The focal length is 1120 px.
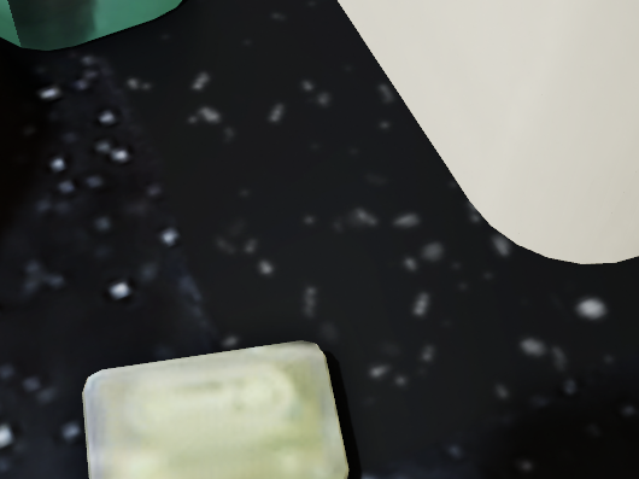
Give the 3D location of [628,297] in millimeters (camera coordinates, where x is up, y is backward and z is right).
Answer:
(-9, -173, 47)

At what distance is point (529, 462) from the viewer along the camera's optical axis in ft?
0.520

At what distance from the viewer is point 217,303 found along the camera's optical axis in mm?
170

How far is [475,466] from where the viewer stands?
15.8cm

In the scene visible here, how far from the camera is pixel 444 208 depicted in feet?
0.591

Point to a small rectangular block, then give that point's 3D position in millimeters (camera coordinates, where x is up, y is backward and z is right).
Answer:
(273, 463), at (-30, -147, -6)

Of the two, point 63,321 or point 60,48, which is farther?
point 60,48

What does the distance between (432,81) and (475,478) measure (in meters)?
0.058

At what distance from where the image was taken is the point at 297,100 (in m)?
0.190

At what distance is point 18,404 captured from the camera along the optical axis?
0.160 metres

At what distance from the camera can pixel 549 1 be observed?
0.112 m

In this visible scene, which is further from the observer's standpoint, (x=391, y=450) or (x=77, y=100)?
(x=77, y=100)

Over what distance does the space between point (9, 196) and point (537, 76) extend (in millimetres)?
91

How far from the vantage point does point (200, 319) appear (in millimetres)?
168

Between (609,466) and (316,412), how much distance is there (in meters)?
0.043

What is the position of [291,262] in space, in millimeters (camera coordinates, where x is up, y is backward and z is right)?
(-4, -174, -4)

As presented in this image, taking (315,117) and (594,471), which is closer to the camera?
(594,471)

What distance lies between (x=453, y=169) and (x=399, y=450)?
0.157 feet
